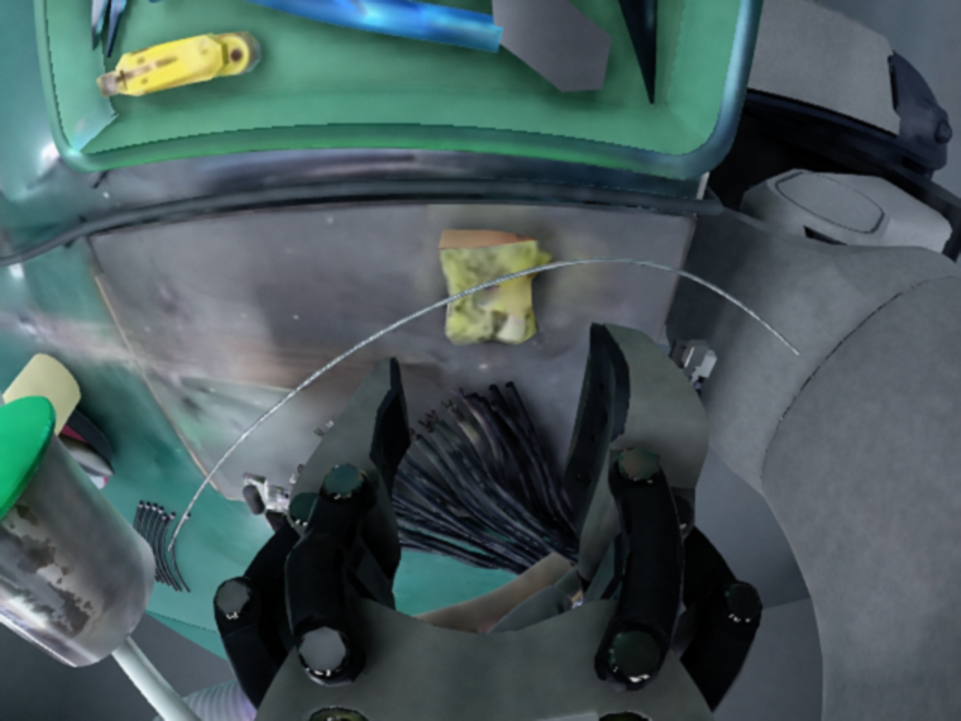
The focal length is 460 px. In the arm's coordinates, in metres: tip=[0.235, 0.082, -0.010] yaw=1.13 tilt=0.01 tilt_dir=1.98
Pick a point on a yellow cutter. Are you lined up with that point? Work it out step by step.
Yellow cutter: pixel (209, 54)
Spot straight below the gripper: (488, 300)
Gap right in the image ~ -0.081 m
Gap up in the image ~ 0.094 m
Image right, in the arm's axes = (cos(yaw), sin(yaw)) = (cos(1.13), sin(1.13)) = (0.427, 0.904)
Image up, in the arm's axes = (-sin(yaw), cos(yaw)) = (-0.904, 0.427)
Move = gap right * image right + gap up * image up = -0.081 * (0.427, 0.904) + 0.094 * (-0.904, 0.427) = (-0.120, -0.033) m
Target = tip + move = (0.235, 0.082) + (-0.120, -0.033) = (0.115, 0.049) m
Distance to move = sqrt((-0.120)**2 + (-0.033)**2) = 0.124 m
Lined up (within 0.02 m)? 0.124 >= 0.02, so no
